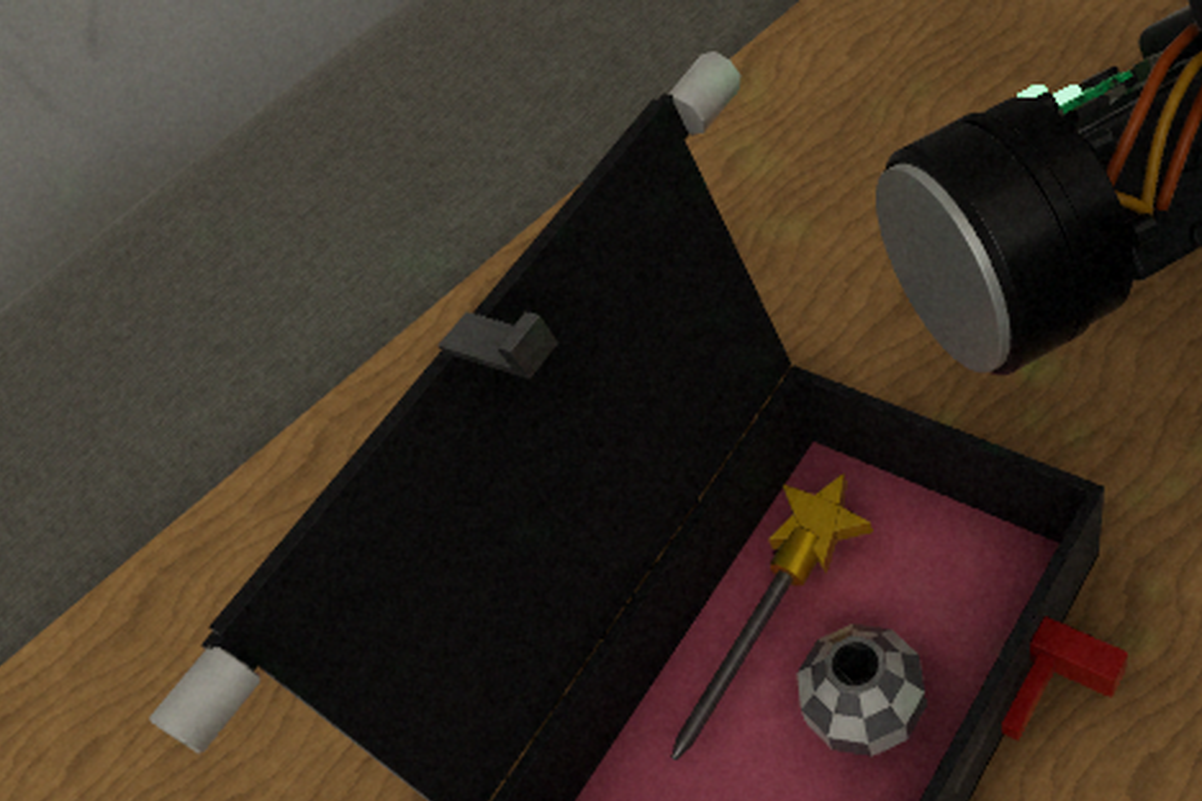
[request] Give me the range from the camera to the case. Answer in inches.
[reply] 10.8 inches
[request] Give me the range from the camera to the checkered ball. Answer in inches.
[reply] 11.3 inches
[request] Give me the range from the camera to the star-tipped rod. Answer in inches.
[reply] 13.1 inches
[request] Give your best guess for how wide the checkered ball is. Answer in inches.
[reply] 1.1 inches
